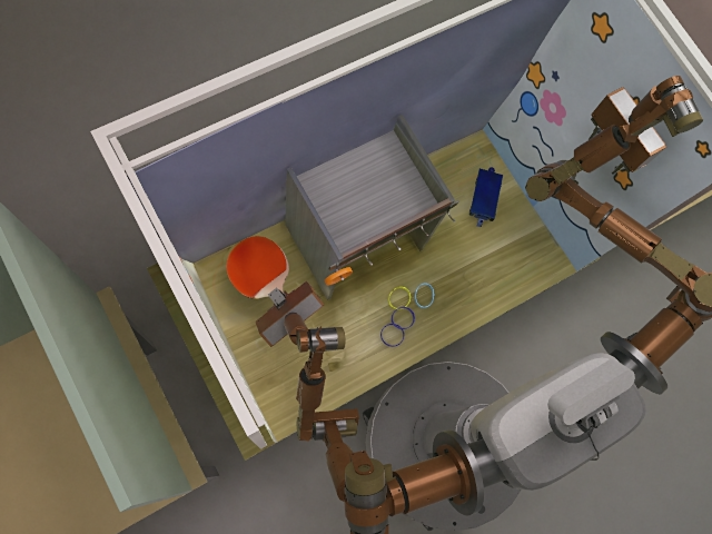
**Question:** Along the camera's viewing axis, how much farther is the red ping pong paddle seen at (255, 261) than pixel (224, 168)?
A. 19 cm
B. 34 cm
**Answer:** B.

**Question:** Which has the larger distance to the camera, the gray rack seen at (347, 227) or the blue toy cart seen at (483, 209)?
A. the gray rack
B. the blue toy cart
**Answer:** B.

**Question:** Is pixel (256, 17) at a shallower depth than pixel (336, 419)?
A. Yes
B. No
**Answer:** B.

